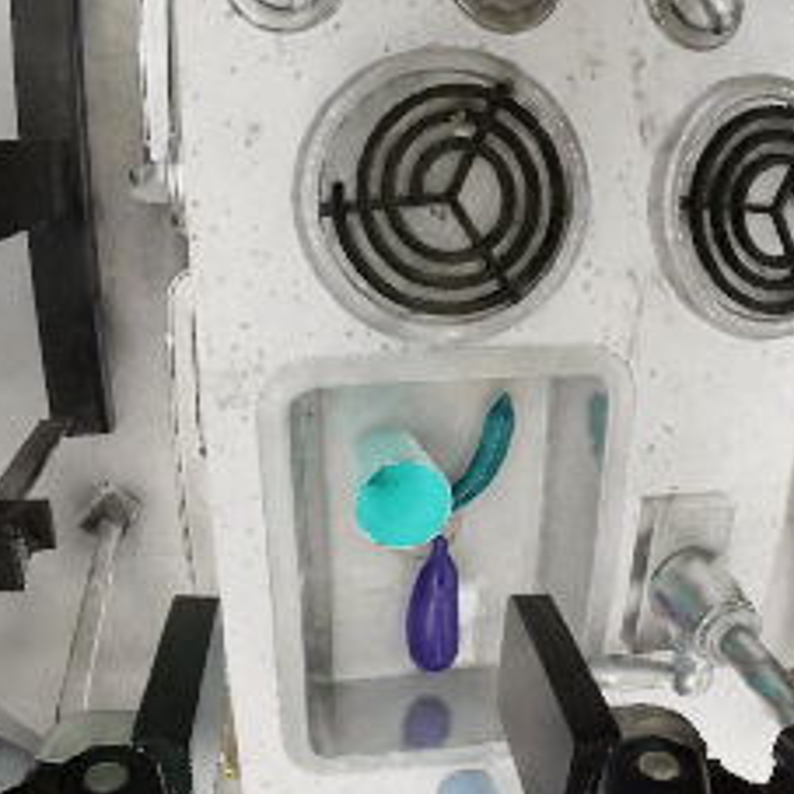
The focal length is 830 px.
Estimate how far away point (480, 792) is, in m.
0.454
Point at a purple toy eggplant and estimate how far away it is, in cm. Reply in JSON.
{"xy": [438, 645], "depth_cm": 48.2}
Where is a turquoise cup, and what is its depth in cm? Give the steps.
Position in the image: (386, 484)
Edge pixels: (402, 427), (402, 548)
Apparent size = 548 − 427 = 121 px
Physical size ≈ 6.6 cm
Depth = focal length × physical size / apparent size = 830 × 6.6 / 121 = 45.3 cm
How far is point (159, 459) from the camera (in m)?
0.985
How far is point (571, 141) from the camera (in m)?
0.330
